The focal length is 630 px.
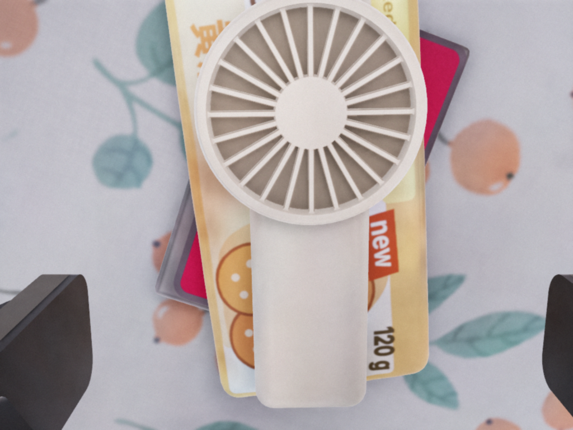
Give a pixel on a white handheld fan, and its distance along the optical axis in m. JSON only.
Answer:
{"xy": [341, 140], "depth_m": 0.168}

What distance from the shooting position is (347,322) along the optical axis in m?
0.190

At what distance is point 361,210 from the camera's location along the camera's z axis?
0.172 meters

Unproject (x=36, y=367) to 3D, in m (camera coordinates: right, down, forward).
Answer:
(-0.037, 0.022, 0.093)

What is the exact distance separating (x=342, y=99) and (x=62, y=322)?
0.306ft

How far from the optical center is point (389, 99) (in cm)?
16.8

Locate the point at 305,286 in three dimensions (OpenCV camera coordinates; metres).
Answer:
(0.006, 0.021, 0.187)

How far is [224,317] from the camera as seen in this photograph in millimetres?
216

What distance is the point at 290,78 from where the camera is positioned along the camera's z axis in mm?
164

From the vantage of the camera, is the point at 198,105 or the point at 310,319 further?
the point at 310,319

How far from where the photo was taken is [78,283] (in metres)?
0.111

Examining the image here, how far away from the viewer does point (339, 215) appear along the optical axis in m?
0.172

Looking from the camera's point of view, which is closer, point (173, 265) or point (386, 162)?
point (386, 162)

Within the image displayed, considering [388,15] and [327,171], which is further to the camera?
[388,15]

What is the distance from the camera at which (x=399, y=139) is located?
0.561 ft

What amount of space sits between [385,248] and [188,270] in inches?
2.96

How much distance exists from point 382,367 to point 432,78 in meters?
0.103

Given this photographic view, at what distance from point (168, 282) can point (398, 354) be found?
8.9cm
